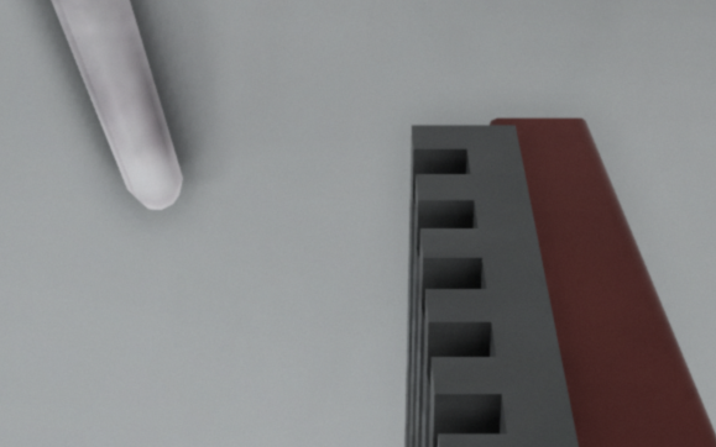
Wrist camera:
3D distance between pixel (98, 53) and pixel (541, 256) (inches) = 2.2
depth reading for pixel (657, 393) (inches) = 2.2
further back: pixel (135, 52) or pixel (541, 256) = pixel (135, 52)
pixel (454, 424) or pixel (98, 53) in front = pixel (454, 424)
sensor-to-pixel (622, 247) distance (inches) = 2.5
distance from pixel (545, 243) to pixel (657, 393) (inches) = 0.4
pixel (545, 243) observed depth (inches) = 2.5
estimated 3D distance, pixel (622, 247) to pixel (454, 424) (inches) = 0.4
